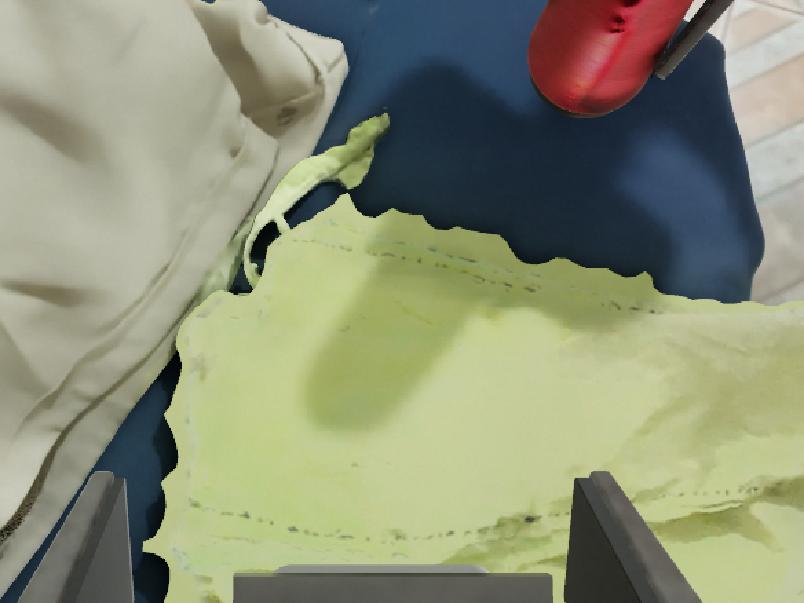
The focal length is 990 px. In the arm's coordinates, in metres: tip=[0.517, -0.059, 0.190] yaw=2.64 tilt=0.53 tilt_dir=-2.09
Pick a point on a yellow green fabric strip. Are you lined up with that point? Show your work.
Yellow green fabric strip: at (299, 181)
Where the gripper would land: (329, 532)
Offset right in the image: about -0.014 m
Offset up in the image: about 0.176 m
Image right, in the arm's axes = (cos(yaw), sin(yaw)) = (cos(2.64), sin(2.64)) = (-0.877, 0.481)
Image up, in the arm's axes = (-sin(yaw), cos(yaw)) = (-0.481, -0.877)
Move = offset right * image right + offset up * image up = -0.014 * (-0.877, 0.481) + 0.176 * (-0.481, -0.877) = (-0.072, -0.161) m
Goal = tip + move = (0.517, -0.059) + (-0.072, -0.161) = (0.445, -0.220) m
Distance to move = sqrt((-0.072)^2 + (-0.161)^2) = 0.176 m
Lined up (within 0.02 m)? 0.176 >= 0.02, so no
